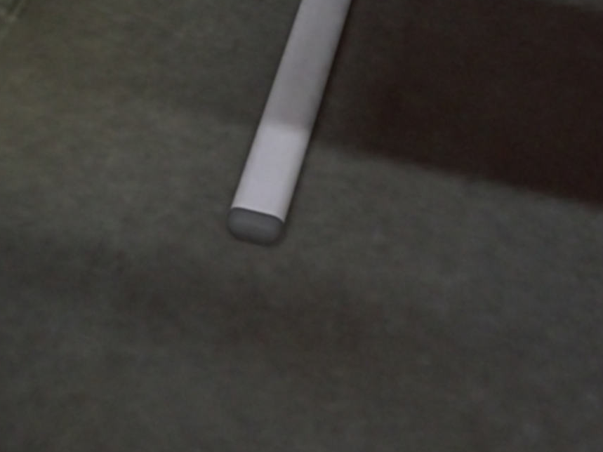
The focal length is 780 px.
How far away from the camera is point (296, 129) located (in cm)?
90.4

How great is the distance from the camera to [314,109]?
0.924m

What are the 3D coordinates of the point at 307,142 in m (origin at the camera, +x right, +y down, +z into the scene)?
(0.007, -0.098, 0.913)

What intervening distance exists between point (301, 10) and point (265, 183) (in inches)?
10.19

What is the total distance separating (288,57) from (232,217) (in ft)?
0.753

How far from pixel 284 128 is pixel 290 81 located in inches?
2.68

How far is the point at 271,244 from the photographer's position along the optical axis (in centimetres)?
86.4

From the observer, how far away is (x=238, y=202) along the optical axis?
0.861 metres

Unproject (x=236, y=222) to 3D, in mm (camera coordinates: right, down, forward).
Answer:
(-72, -4, 850)

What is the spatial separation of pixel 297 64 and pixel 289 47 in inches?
1.20

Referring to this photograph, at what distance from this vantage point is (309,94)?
0.927m

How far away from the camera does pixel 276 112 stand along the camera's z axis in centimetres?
91.4

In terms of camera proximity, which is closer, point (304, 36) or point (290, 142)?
point (290, 142)

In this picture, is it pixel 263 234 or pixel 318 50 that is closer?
pixel 263 234

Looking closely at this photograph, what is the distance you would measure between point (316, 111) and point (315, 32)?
11.2cm

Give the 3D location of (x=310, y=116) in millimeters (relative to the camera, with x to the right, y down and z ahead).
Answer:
(11, -130, 918)

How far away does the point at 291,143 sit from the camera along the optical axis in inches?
35.25

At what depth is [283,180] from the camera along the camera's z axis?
0.873 meters

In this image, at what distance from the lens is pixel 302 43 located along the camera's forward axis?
3.153ft

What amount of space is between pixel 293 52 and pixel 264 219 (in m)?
0.233
